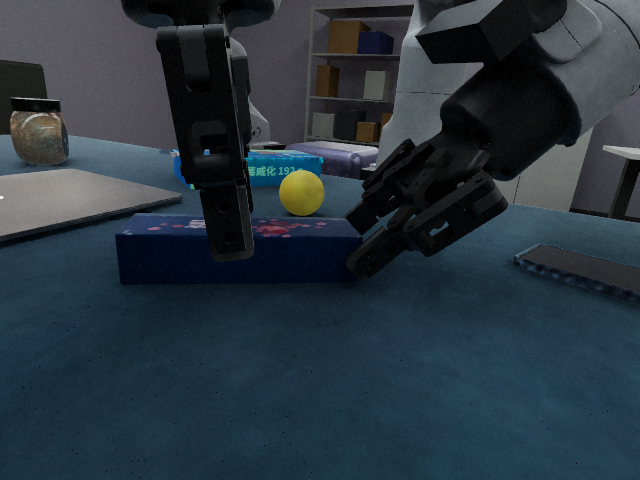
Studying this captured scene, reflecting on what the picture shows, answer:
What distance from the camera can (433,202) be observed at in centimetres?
26.9

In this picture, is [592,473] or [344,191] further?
[344,191]

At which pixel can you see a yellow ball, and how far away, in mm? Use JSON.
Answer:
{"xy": [299, 199], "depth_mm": 414}

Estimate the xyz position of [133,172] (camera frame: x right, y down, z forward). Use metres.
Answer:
(-0.298, -0.108, 0.617)

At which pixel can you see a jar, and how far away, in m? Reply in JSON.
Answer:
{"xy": [35, 146], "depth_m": 0.593}

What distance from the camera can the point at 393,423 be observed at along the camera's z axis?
0.16 metres

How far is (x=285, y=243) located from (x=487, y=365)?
141 millimetres

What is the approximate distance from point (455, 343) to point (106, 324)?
0.634 ft

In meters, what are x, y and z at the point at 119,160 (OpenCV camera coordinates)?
(-0.372, -0.147, 0.715)

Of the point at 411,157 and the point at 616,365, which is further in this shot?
the point at 411,157

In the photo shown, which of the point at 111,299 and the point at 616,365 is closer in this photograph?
the point at 616,365

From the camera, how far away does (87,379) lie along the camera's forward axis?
0.557 ft

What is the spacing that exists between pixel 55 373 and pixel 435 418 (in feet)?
0.55

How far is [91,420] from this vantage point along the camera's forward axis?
0.15 metres

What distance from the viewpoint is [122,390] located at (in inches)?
6.49

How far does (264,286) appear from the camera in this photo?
26.7cm

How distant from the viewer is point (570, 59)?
0.23m

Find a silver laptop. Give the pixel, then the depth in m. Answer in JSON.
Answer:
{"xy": [88, 193], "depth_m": 0.425}

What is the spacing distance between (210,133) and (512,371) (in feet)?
0.62

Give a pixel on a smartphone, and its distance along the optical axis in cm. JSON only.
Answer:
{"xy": [585, 272], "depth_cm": 31.0}

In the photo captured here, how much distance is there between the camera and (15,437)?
5.49 inches
